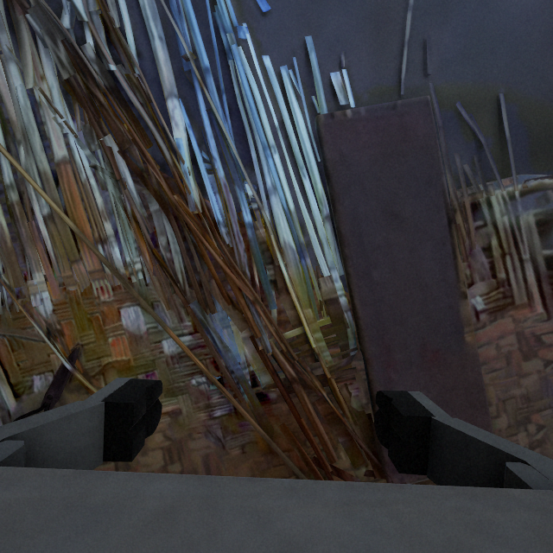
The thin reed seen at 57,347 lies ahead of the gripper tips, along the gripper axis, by two hundred sixty-four millimetres.
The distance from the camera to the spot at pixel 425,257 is three hundred forty-four millimetres.
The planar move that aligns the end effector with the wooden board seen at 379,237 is one hundred fifty-eight millimetres to the right and ninety-six millimetres up.
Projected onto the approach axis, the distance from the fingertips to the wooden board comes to two hundred fifty-six millimetres.
